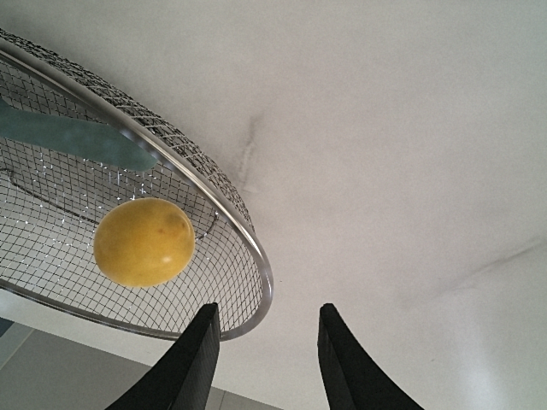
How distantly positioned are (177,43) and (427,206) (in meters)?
0.164

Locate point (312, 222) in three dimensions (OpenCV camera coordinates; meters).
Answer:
(0.027, 0.012, 0.205)

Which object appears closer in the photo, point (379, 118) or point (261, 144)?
point (379, 118)

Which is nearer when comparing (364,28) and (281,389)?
(364,28)

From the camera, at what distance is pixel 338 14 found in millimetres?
123

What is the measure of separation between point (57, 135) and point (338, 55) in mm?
151

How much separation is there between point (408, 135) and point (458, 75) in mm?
33

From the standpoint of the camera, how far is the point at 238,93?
0.508ft

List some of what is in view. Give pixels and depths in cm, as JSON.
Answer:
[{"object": "silver wire mesh basket", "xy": [163, 153], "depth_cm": 10.5}, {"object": "yellow lemon", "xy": [126, 249], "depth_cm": 16.4}]

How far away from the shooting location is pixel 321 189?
184mm

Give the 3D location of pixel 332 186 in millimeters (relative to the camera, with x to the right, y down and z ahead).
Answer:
(37, -11, 181)

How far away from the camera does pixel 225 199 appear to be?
118 mm

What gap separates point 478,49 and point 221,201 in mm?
122

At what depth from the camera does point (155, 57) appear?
0.152m

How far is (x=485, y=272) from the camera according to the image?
0.660 feet

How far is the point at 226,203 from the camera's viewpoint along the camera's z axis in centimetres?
11.8

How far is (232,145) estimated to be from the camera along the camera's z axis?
177 millimetres

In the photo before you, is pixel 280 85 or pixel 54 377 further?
pixel 54 377
